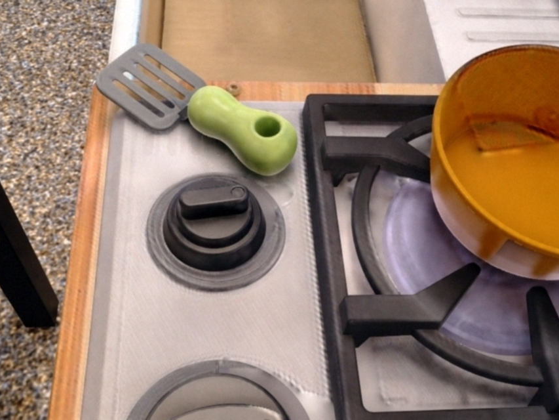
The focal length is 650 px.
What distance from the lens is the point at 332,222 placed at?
0.744 ft

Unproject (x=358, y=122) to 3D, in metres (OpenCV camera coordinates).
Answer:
(0.033, -0.036, 0.268)

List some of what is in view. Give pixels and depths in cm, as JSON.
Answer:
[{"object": "stove knob", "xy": [234, 220], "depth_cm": 21.9}]

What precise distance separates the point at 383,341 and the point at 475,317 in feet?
0.105

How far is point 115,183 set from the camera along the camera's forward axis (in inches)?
9.60

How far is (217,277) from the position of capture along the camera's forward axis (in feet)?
0.724

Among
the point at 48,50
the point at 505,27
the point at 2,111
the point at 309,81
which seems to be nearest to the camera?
the point at 505,27

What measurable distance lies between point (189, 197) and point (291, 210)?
4.4 centimetres

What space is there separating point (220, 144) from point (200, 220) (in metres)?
0.048

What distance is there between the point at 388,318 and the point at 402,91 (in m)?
0.134

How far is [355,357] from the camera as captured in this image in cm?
20.0

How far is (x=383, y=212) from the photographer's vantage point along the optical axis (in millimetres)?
243

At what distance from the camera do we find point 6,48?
1031mm

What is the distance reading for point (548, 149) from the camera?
0.776 feet

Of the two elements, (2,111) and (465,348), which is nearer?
(465,348)

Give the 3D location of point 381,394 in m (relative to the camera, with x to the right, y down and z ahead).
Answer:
(0.032, 0.058, 0.204)

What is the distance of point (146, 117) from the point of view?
25.5 cm

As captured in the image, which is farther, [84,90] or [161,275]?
[84,90]
